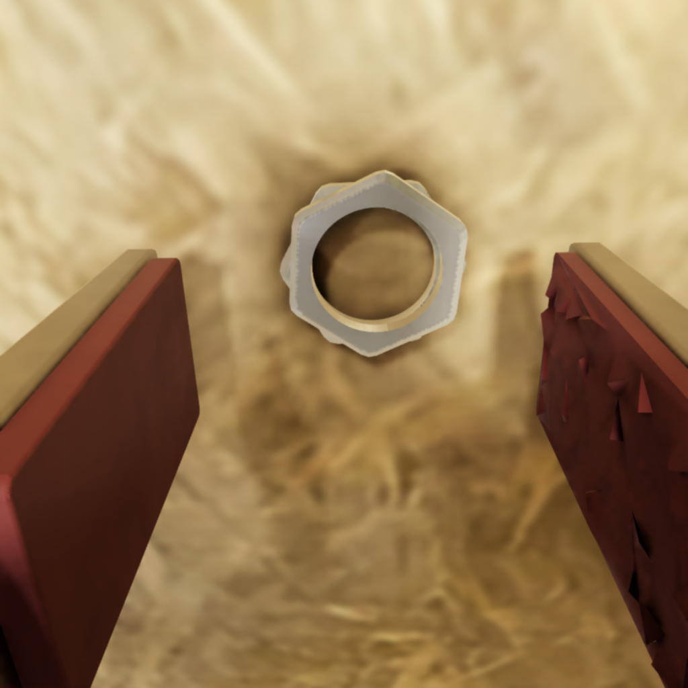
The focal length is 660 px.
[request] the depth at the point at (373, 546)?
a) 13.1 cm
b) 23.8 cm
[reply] a
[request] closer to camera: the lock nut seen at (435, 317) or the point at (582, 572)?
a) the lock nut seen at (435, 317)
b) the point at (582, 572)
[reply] a
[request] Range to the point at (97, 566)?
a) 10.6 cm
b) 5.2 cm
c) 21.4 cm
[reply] b
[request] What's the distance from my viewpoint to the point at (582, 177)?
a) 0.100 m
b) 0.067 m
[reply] a
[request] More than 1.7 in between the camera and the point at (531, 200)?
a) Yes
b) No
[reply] a
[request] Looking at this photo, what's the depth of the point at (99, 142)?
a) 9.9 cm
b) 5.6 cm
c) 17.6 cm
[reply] a
